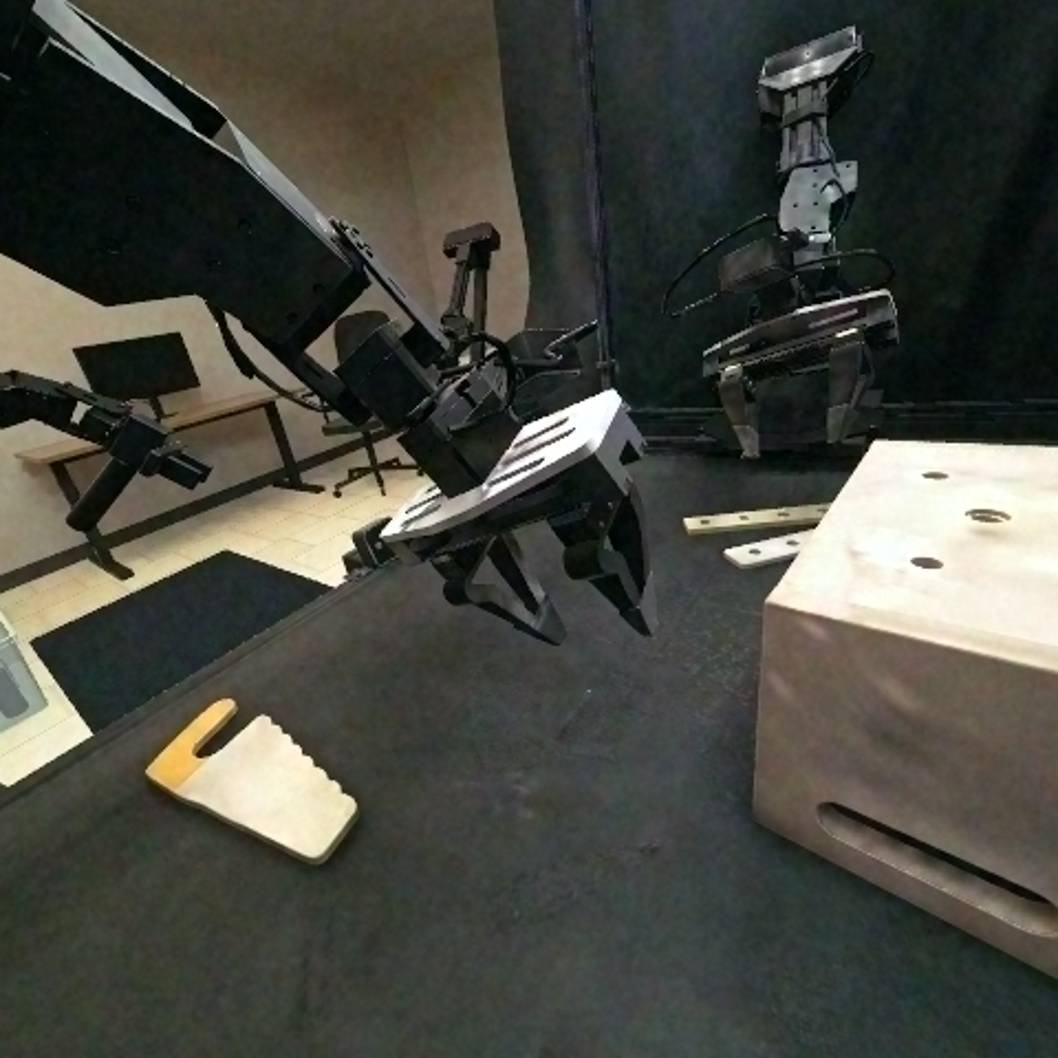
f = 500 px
What's the straight distance from the whitish strip at pixel <763, 556> over to the pale yellow strip at pixel <750, 519>?
Answer: about 7.8 centimetres
Let me know whether the saw at pixel <263, 761> exceeds 5 centimetres in width.
Answer: yes
Between the whitish strip at pixel <763, 556> and the saw at pixel <263, 761>, which is further from where the shot was taken?
Answer: the whitish strip
